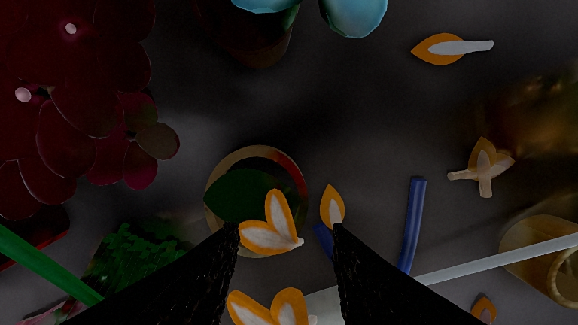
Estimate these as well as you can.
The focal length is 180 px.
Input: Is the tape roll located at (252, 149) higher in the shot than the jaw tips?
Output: Yes
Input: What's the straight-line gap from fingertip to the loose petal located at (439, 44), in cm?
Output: 16.3 cm
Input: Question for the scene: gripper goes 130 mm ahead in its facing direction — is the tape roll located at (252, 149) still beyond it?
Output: No
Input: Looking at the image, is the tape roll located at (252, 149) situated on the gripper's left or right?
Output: Left
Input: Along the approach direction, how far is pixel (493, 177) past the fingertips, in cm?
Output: 6.3 cm
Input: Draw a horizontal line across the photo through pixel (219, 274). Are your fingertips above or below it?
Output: Above
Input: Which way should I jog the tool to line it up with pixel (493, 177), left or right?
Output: Right
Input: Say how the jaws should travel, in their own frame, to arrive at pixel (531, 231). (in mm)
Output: Right 203 mm, down 41 mm, forward 46 mm
